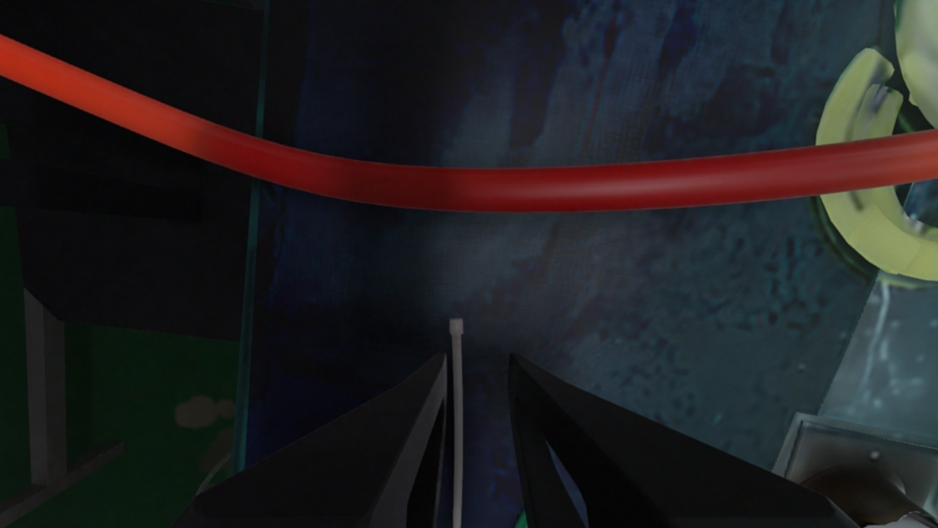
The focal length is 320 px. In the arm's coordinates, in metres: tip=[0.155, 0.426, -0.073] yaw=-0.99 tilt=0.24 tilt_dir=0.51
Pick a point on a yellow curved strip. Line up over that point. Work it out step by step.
Yellow curved strip: at (893, 254)
Spot straight below the gripper: (474, 351)
Gap right in the image ≈ 0.148 m
Gap up in the image ≈ 0.036 m
Image right, in the arm's axes = (cos(yaw), sin(yaw)) = (cos(-0.99), sin(-0.99)) = (0.549, -0.836)
Image up, in the arm's axes = (-sin(yaw), cos(yaw)) = (0.836, 0.549)
Move = gap right · image right + gap up · image up = 0.148 · (0.549, -0.836) + 0.036 · (0.836, 0.549) = (0.111, -0.104) m
Goal = tip + move = (0.155, 0.426) + (0.111, -0.104) = (0.266, 0.322) m
Distance to move = √(0.111² + (-0.104)²) = 0.152 m
Lined up before the move (within 0.02 m)? 0.152 ≥ 0.02, so no
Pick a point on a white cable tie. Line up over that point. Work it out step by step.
White cable tie: at (458, 396)
Spot straight below the gripper: (474, 351)
Gap right in the image ≈ -0.007 m
Gap up in the image ≈ -0.017 m
Image right, in the arm's axes = (cos(yaw), sin(yaw)) = (cos(-0.99), sin(-0.99)) = (0.549, -0.836)
Image up, in the arm's axes = (-sin(yaw), cos(yaw)) = (0.836, 0.549)
Move = gap right · image right + gap up · image up = -0.007 · (0.549, -0.836) + (-0.017) · (0.836, 0.549) = (-0.018, -0.003) m
Goal = tip + move = (0.155, 0.426) + (-0.018, -0.003) = (0.137, 0.423) m
Distance to move = √((-0.018)² + (-0.003)²) = 0.018 m
Lined up before the move (within 0.02 m)? 0.018 < 0.02, so yes
